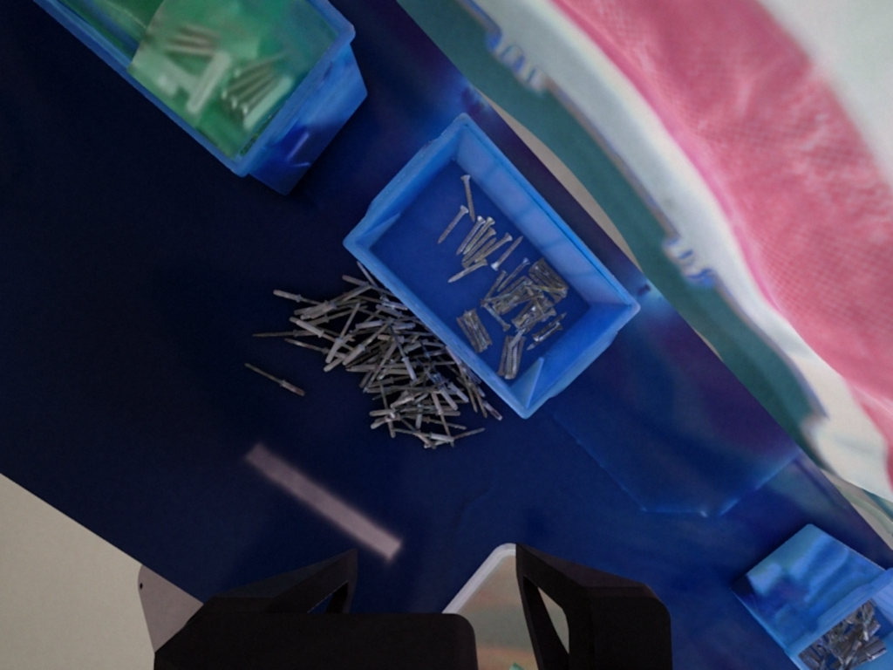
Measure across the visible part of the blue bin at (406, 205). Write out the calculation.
Real size ≈ 15.0 cm
Edges: (398, 173), (589, 364)
Size in pixels = √((589 − 398)² + (364 − 173)²) = 270 px
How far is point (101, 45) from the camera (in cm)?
15.9
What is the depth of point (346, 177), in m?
0.22
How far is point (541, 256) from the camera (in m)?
0.23
